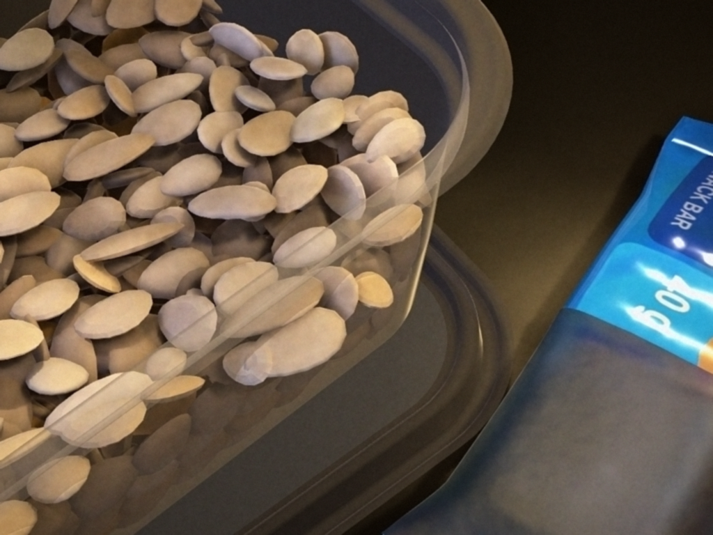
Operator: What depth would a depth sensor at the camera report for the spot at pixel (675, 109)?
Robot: 29.1 centimeters
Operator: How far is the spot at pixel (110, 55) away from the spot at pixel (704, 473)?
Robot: 15.8 centimeters
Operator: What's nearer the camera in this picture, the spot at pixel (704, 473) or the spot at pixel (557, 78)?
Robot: The spot at pixel (704, 473)
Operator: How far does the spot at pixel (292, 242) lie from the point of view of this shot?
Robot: 21.9 centimeters
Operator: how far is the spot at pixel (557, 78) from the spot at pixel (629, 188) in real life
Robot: 3.9 centimeters
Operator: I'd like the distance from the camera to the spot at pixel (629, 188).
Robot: 28.0 centimeters
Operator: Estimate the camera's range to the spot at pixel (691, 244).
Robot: 25.1 centimeters
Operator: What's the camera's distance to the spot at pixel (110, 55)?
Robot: 26.7 centimeters
